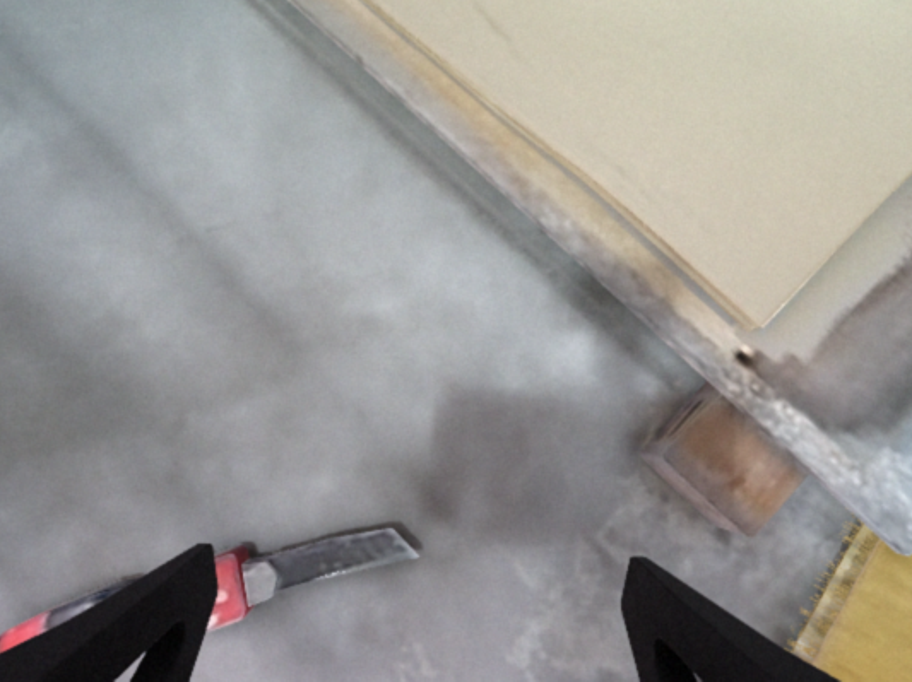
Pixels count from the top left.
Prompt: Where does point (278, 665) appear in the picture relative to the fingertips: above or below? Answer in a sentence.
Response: In the picture, point (278, 665) is below the fingertips.

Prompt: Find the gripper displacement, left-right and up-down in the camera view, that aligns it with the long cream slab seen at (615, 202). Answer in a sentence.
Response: The sideways and vertical offset from the gripper's axis to the long cream slab seen at (615, 202) is 94mm right and 67mm up.

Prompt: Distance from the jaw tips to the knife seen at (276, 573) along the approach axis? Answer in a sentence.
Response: The fingertips would draw level with the knife seen at (276, 573) after a forward move of 115mm.

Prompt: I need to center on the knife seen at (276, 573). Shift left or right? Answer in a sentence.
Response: To grasp the knife seen at (276, 573), the jaws have to slide left.

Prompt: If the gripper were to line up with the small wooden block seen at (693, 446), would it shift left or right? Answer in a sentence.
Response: To bring the tool in line with the small wooden block seen at (693, 446), nudge it right.

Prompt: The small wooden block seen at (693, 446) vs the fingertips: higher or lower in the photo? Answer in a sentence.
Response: The small wooden block seen at (693, 446) is higher in the photo.

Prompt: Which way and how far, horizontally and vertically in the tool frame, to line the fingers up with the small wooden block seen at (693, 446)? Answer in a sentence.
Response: To line the gripper up with the small wooden block seen at (693, 446) in its own frame, it should move 128mm right and 42mm down.

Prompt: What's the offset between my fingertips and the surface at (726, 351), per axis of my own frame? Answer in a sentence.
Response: The move that takes the tool tip to the surface at (726, 351), in its own frame, is 144mm right, 1mm up and 142mm forward.

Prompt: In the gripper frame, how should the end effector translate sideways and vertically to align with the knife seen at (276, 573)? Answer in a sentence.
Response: The alignment correction needed for the knife seen at (276, 573) in the gripper's frame is 75mm left and 116mm down.

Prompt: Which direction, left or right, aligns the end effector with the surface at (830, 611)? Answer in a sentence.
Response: To grasp the surface at (830, 611), the jaws have to slide right.

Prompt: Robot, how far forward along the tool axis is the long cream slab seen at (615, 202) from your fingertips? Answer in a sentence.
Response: The gripper's remaining advance to be level with the long cream slab seen at (615, 202) is 175mm.

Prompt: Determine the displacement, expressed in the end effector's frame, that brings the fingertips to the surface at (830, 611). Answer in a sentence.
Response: In the end effector's own frame, reaching the surface at (830, 611) takes a move of 197mm right, 119mm down and 106mm forward.

